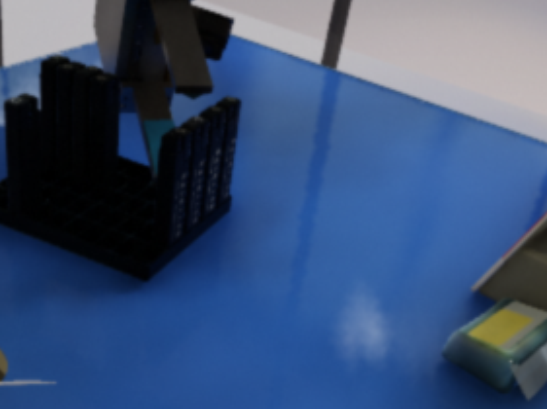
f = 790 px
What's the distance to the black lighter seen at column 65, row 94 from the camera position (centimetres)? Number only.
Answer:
50.7
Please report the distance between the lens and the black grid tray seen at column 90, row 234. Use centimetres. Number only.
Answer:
47.7
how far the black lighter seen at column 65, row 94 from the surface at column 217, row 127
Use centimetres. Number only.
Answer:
10.3
